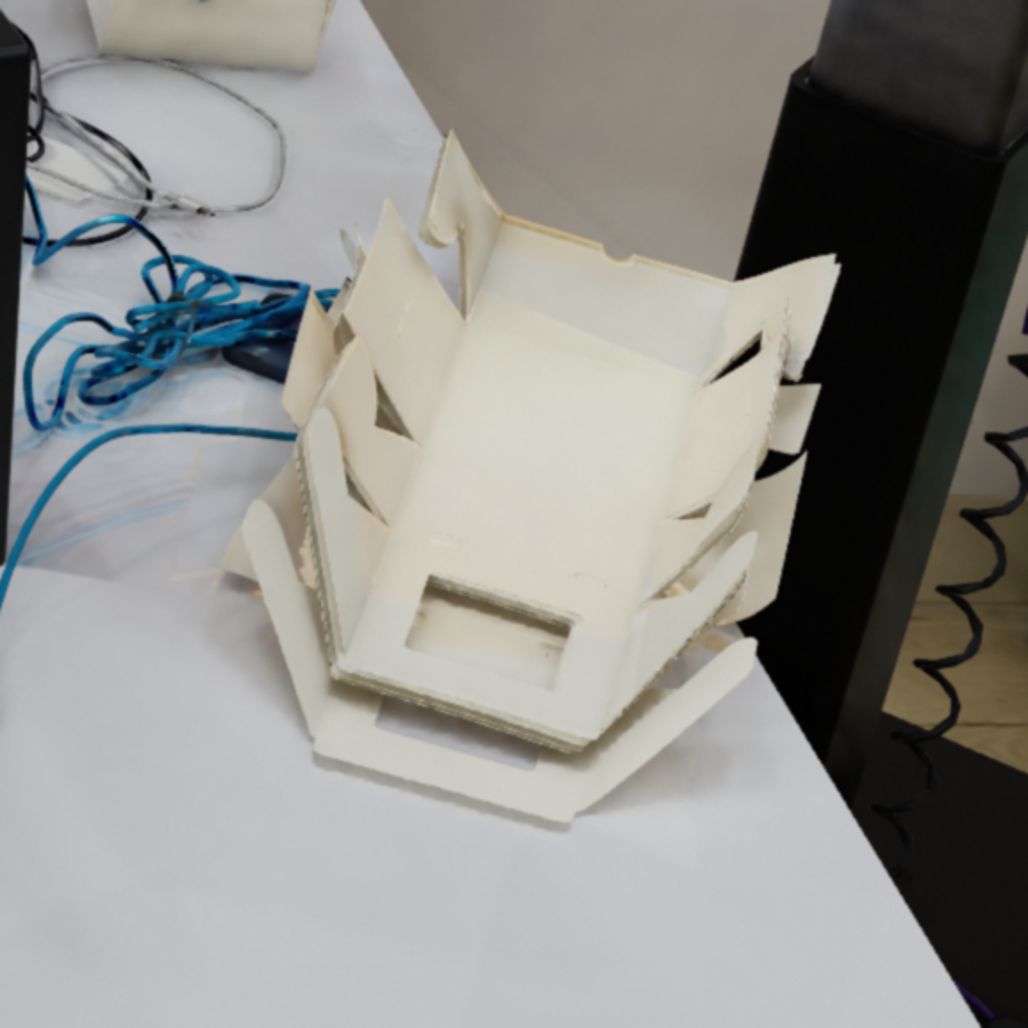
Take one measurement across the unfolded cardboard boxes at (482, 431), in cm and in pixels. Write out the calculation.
True size ≈ 20.8 cm
Endpoints: (329, 387), (738, 504)
Apparent size = sqrt((738 - 329)^2 + (504 - 387)^2) = 425 px
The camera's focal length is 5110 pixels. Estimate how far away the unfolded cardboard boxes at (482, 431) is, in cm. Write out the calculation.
Depth = focal length * true size / apparent size = 5110 * 20.8 / 425 = 250.1 cm
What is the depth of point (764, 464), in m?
3.106
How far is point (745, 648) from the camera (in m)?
2.403
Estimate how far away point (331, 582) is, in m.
2.401
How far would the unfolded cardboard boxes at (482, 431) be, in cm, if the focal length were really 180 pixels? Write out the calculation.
Depth = focal length * true size / apparent size = 180 * 20.8 / 425 = 8.8 cm
